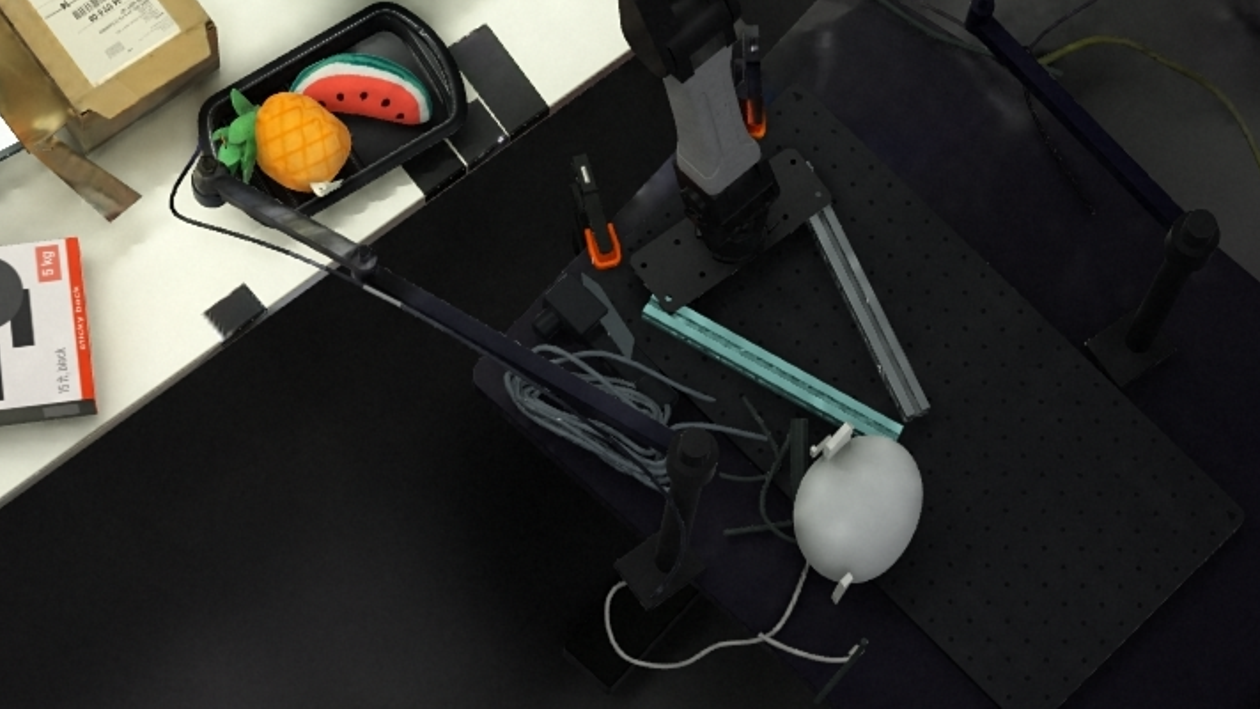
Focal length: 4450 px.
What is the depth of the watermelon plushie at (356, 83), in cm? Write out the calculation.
Actual size ≈ 12.5 cm
Edges: (299, 74), (428, 95)
Size in pixels = √((428 - 299)² + (95 - 74)²) = 131 px
Distance from the camera = focal length · actual size / size in pixels = 4450 · 12.5 / 131 = 424.6 cm
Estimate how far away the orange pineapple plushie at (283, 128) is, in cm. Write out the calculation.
Actual size ≈ 8.5 cm
Edges: (275, 180), (290, 92)
Size in pixels = √((290 - 275)² + (180 - 92)²) = 89 px
Distance from the camera = focal length · actual size / size in pixels = 4450 · 8.5 / 89 = 425.0 cm
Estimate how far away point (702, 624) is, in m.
4.92
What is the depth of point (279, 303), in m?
4.23
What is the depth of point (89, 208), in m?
4.24
